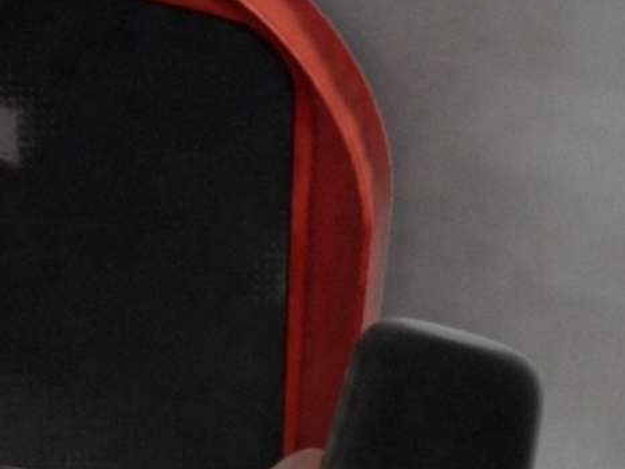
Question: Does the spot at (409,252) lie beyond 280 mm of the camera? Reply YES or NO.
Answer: NO

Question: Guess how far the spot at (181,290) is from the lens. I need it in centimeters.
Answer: ~9.5 cm

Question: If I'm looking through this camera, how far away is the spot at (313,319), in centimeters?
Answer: ~9.0 cm

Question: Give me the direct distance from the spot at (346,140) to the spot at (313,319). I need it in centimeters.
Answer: ~3.0 cm

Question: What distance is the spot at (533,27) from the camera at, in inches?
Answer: ~3.7 in

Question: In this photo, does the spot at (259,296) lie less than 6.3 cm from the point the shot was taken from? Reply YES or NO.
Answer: NO

